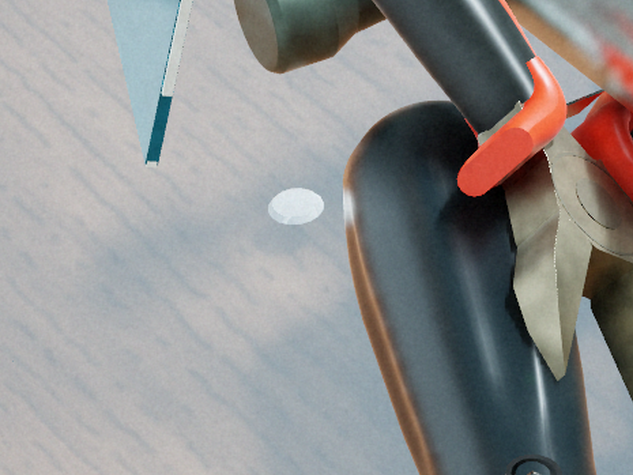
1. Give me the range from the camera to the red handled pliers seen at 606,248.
18.0 in
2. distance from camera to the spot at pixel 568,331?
17.7 in
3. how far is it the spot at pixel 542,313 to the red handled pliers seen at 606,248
0.5 in
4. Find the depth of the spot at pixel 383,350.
18.3 in
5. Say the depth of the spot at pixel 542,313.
17.7 in
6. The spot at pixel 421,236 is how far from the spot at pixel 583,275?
0.8 in
